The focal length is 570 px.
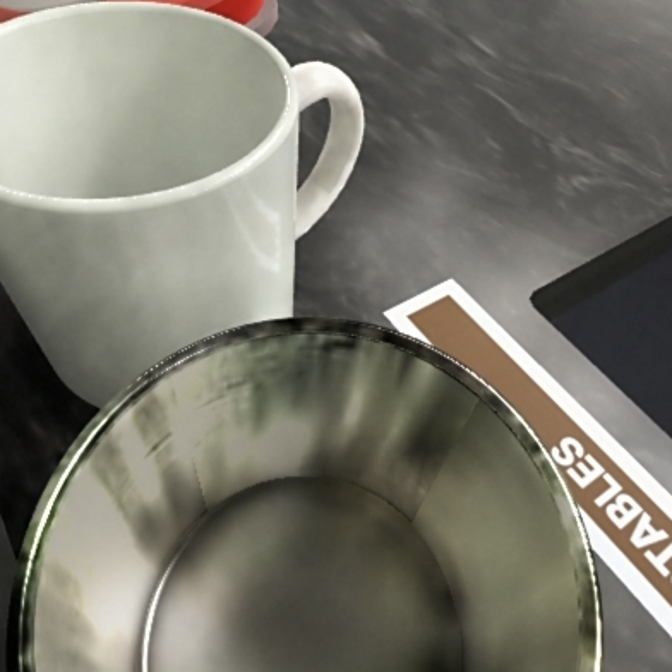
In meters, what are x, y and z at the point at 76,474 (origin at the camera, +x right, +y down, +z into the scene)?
(-0.041, 0.022, 0.090)

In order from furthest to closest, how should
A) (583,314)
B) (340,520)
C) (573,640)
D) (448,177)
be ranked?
1. (583,314)
2. (448,177)
3. (340,520)
4. (573,640)

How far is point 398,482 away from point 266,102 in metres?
0.10

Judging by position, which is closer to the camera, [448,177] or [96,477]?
[96,477]

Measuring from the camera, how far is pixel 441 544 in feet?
0.49

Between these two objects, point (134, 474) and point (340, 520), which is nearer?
point (134, 474)

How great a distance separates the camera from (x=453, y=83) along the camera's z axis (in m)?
0.31

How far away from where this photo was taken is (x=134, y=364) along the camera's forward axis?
14.1 centimetres

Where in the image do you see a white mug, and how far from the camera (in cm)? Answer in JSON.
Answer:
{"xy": [196, 216], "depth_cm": 11.0}

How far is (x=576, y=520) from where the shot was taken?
8.9cm

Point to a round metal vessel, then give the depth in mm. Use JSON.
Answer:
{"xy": [417, 642], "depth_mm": 147}

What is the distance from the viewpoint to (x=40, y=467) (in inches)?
6.60

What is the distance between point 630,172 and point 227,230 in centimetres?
23.2

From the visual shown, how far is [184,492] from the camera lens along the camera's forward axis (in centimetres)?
14.0

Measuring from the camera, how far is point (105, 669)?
0.368 ft

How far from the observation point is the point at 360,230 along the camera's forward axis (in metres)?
0.23

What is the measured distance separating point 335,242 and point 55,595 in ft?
0.55

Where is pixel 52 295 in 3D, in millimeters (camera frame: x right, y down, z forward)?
(-60, -9, 122)

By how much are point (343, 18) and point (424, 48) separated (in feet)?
0.18
